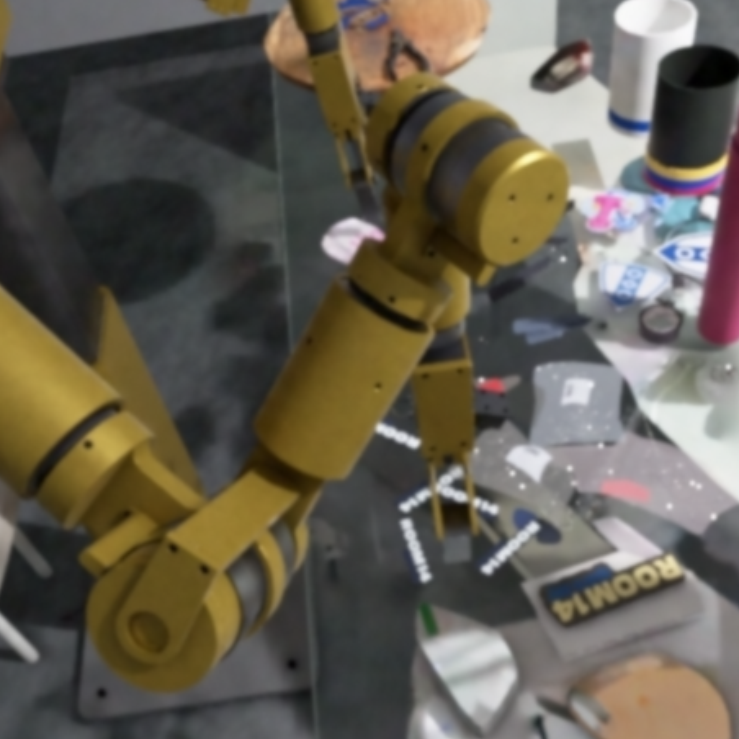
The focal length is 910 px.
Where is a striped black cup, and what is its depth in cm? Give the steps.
Location: (690, 103)
Edges: (651, 112), (732, 126)
Span in the image = sqrt((732 - 651)^2 + (126 - 112)^2) = 82 px
Actual span ≈ 10.1 cm
Distance from the camera = focal length * actual span / span in the image = 910 * 10.1 / 82 = 112.1 cm
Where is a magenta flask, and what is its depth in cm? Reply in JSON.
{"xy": [728, 272], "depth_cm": 96.2}
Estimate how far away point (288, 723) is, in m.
1.648
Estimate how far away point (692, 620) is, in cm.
85.5
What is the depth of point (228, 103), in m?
2.857
